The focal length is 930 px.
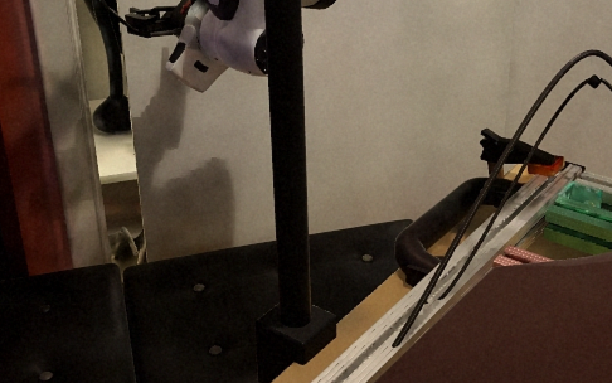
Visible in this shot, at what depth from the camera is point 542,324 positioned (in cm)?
71.3

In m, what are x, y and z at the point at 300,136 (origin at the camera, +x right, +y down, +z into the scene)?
(-0.005, -0.047, 0.789)

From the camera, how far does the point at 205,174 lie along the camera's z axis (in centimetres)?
162.7

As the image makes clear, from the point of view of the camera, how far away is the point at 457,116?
1.703 metres

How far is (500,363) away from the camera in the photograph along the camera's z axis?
67.7cm

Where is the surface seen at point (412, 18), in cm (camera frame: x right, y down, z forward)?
(18.3, -29.8, 158.0)

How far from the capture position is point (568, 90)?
1792 mm

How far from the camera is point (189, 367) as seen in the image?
1.283m

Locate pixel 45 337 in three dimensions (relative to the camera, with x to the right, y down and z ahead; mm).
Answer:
(-365, 202, 1325)

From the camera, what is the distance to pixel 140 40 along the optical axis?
4.839 feet

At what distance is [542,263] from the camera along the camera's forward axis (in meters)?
0.826

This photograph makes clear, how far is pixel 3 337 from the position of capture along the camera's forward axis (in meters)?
1.325
